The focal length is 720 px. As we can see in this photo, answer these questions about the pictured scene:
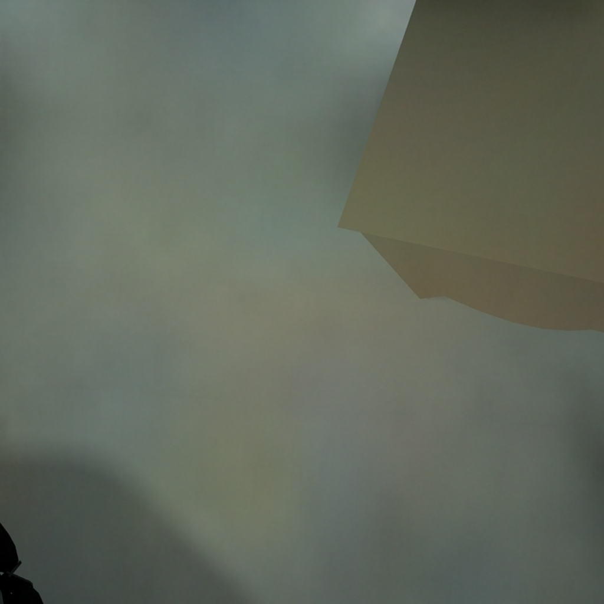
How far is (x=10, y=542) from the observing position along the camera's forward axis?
20.41 inches

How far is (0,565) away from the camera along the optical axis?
1.676ft

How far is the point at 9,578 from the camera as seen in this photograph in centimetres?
50.4

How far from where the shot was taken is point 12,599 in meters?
0.49

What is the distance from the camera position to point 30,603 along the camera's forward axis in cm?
48.8

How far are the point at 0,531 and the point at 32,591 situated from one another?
0.05m

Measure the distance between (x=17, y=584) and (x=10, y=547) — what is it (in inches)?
1.03

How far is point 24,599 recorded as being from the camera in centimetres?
49.0

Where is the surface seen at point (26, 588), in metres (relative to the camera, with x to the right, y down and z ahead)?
(-0.192, 0.199, 0.502)

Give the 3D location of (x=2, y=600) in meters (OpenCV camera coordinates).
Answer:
(-0.199, 0.197, 0.478)

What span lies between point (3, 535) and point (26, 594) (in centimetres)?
4.7

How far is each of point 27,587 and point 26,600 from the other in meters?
0.01

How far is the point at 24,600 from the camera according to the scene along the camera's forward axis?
489 mm

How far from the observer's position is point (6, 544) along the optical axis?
20.24 inches

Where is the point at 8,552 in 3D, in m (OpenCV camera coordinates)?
(-0.209, 0.178, 0.514)

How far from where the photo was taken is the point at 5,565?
1.680ft

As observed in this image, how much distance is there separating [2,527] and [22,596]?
0.178ft
